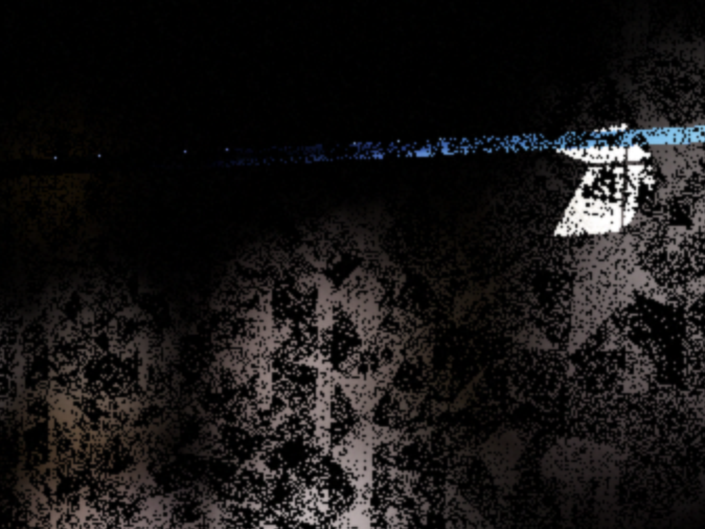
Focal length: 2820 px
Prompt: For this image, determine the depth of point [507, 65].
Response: 9.7 feet.

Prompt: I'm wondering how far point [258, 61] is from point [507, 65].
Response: 1.3 feet.

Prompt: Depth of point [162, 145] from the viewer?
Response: 8.6 feet.

